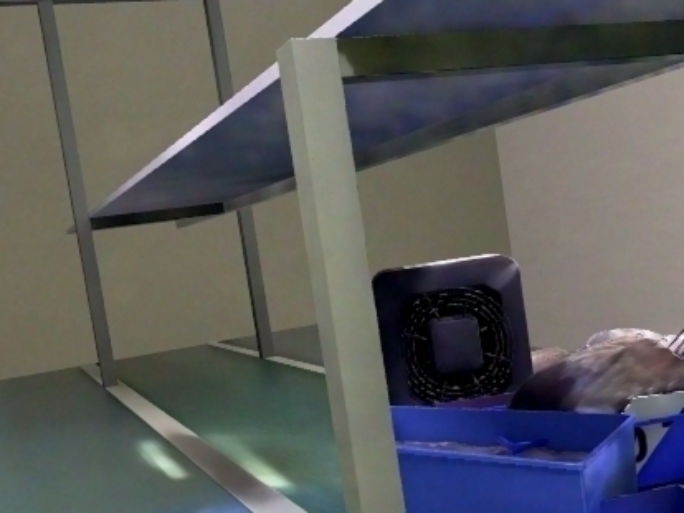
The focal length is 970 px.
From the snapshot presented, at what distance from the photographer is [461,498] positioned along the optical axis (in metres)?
0.866

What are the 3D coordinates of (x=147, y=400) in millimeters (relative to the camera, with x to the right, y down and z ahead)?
(-449, 335, 2291)

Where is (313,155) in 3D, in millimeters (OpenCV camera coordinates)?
(-21, -74, 725)

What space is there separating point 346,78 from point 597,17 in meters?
0.218

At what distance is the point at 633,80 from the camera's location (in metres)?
1.000

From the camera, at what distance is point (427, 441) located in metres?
1.101

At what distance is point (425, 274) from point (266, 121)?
0.376m

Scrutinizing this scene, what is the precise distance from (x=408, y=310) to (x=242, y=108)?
1.612 ft

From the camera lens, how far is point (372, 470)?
732mm

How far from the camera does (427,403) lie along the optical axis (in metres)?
1.439

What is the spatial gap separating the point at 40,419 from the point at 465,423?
4.709 feet

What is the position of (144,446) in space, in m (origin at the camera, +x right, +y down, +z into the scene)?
(-0.339, 0.329, 1.695)

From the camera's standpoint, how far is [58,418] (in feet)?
7.245

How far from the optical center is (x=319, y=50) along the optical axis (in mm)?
729

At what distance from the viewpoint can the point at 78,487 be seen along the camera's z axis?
1444mm

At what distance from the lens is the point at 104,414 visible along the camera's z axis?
7.050 ft
